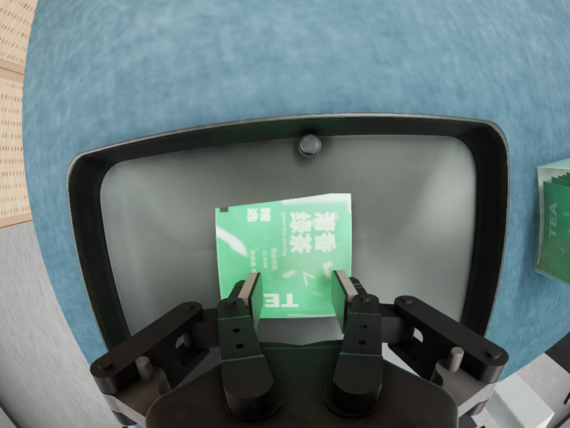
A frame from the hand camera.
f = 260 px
> distance from camera to the surface at (266, 89)?
~15.8 centimeters
> Depth estimate for the surface at (389, 316), please.
~9.8 centimeters
> Can you tell how far the surface at (150, 65) is from the camera?
~15.6 centimeters
> Distance from the surface at (150, 65) to the surface at (213, 262)?
~15.7 centimeters
> The surface at (50, 279) is how far from the surface at (536, 311)?
~53.6 centimeters
